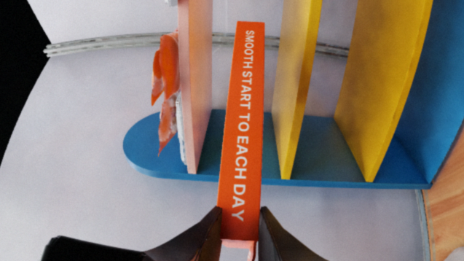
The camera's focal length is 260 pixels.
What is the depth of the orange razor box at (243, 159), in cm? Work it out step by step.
Real size ≈ 2.3 cm
Opposite edges: (221, 158), (262, 160)
Size in the image = sqrt((262 - 221)^2 + (160 - 158)^2) = 41 px
Distance from the camera = focal length * real size / size in the image = 260 * 2.3 / 41 = 14.6 cm
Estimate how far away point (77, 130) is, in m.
0.485
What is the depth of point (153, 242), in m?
0.401
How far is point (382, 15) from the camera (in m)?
0.290
